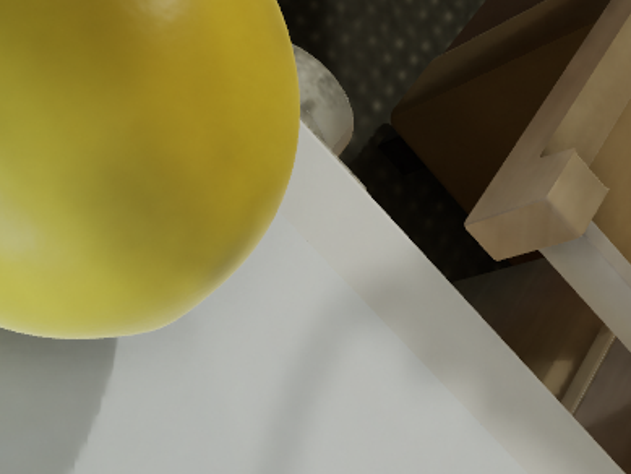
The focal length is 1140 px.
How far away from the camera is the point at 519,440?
9.53 inches

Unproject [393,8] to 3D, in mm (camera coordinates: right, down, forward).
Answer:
(87, -255, 1284)

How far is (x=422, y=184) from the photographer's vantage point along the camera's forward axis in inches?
49.49

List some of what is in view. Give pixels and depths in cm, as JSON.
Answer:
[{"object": "yellow lemon", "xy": [88, 135], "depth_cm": 13.2}]

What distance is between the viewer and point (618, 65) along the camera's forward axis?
0.41m

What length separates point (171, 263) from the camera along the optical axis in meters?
0.14

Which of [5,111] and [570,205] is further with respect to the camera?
[570,205]

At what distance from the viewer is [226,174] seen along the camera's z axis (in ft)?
0.47

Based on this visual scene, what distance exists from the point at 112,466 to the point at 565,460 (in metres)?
0.10

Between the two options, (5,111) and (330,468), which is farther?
(330,468)

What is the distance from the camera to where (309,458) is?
213 mm

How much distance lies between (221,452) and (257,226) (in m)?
0.06

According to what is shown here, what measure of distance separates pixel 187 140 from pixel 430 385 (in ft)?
0.36

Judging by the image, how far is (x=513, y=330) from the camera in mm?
949

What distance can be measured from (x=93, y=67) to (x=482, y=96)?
93.9 cm

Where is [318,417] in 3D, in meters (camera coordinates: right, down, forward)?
(0.001, 0.034, 0.216)

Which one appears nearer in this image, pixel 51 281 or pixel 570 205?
pixel 51 281

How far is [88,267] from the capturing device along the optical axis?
0.457 ft
